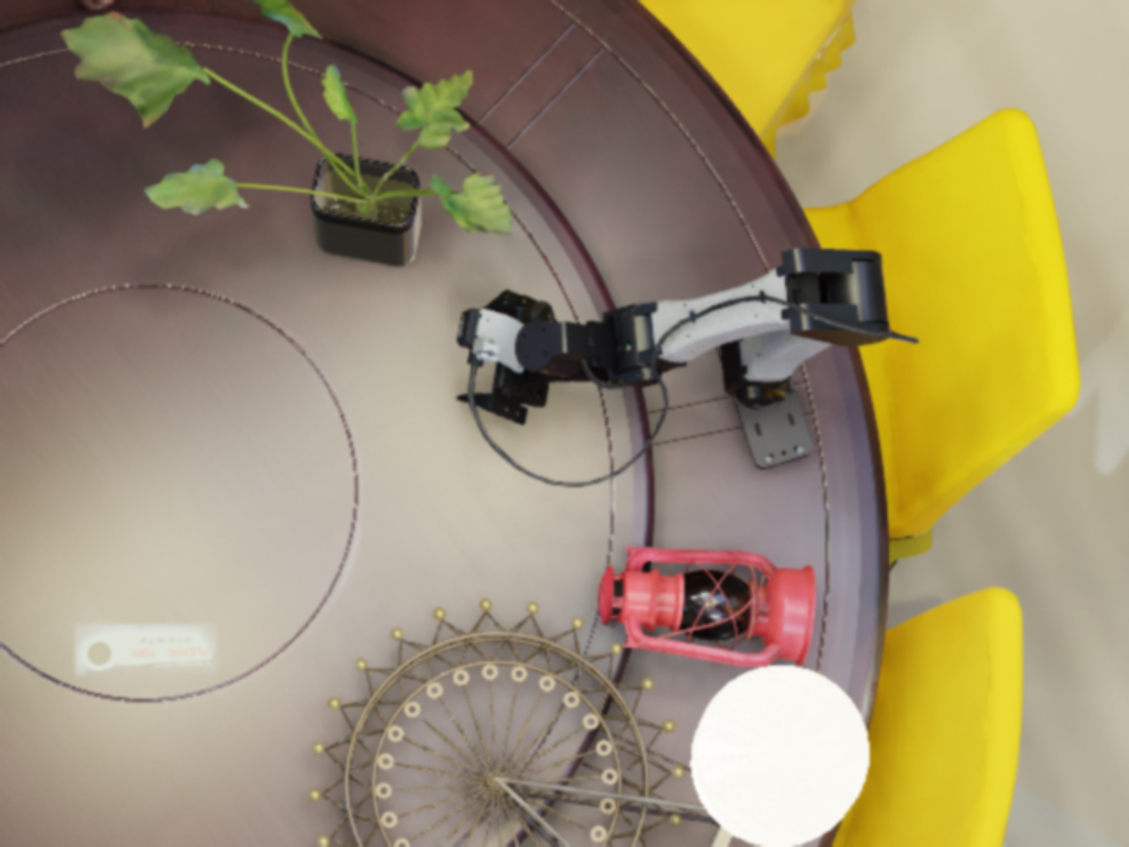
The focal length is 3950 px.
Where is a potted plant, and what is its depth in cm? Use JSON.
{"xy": [154, 82], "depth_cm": 425.5}
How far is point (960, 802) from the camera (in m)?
4.419
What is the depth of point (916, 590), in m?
5.322
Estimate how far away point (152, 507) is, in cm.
449.6
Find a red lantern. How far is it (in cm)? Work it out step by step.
Position in the image: (727, 616)
Endpoints: (599, 585), (814, 620)
Size in the image = sqrt((814 - 599)**2 + (620 - 585)**2) = 218 px
Real size ~ 24.4 cm
Distance = focal length * real size / size in the image = 3950 * 24.4 / 218 = 442.1 cm
